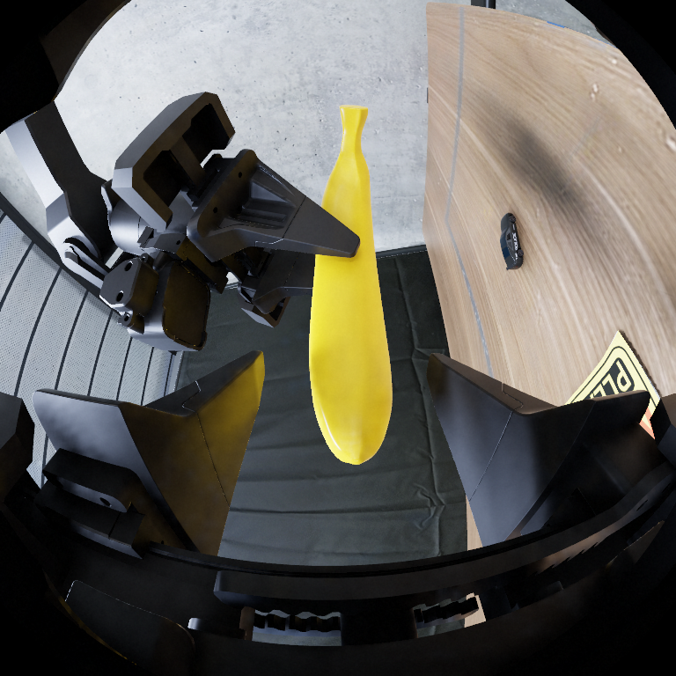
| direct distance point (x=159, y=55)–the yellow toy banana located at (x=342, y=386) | 82.1 cm. |
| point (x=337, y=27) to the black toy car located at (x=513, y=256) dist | 59.7 cm. |
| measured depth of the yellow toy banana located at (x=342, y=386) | 9.5 cm. |
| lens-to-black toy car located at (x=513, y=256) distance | 30.2 cm. |
